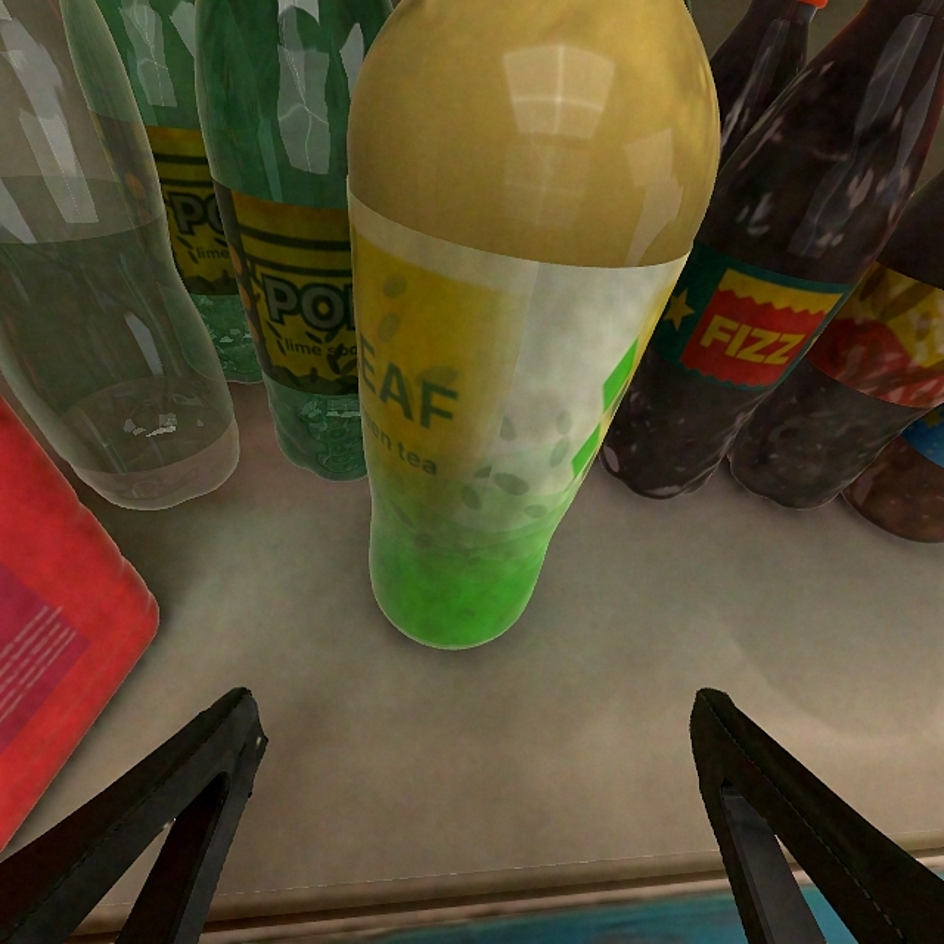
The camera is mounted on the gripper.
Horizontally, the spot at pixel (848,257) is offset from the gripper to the right.
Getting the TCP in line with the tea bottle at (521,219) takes 7mm to the right and 90mm up.
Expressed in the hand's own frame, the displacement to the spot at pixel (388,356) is 16mm to the left, 68mm up and 23mm forward.
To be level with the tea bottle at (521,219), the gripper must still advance 7mm.
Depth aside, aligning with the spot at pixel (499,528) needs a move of 6mm to the right and 26mm up.
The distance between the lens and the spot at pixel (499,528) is 106mm.
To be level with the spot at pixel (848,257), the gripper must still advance 104mm.
